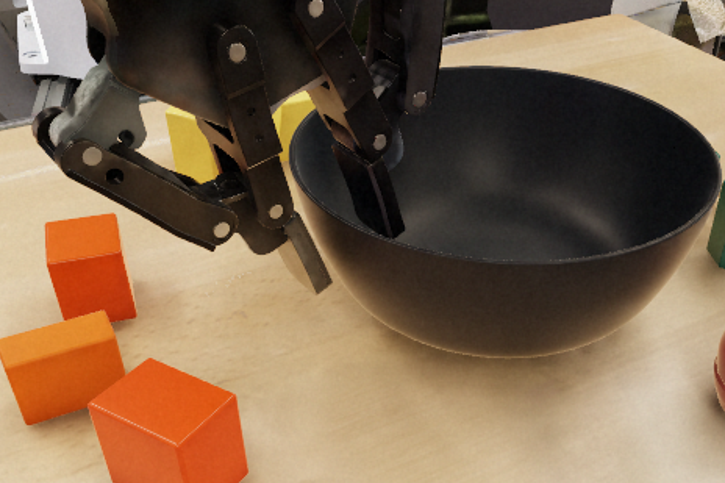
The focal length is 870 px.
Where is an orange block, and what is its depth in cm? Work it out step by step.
Position in the image: (194, 421)
Opposite edges: (95, 398), (246, 476)
Apparent size = √((246 − 95)² + (476 − 398)²) = 170 px
True size ≈ 5.4 cm
Depth = focal length × true size / apparent size = 870 × 5.4 / 170 = 27.6 cm
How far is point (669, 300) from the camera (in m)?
0.384
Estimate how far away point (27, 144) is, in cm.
47.8
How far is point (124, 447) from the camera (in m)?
0.271
